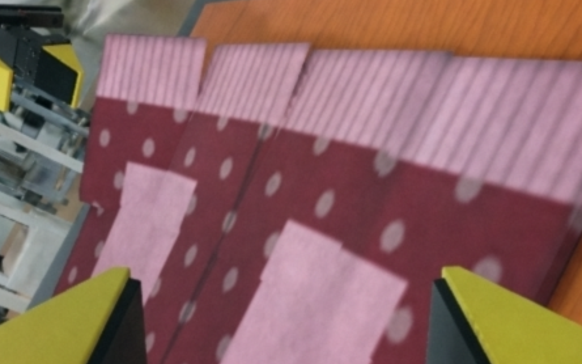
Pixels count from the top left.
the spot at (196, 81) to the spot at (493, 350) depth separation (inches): 11
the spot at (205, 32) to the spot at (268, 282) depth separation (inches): 7
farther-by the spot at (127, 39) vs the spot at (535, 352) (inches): 12
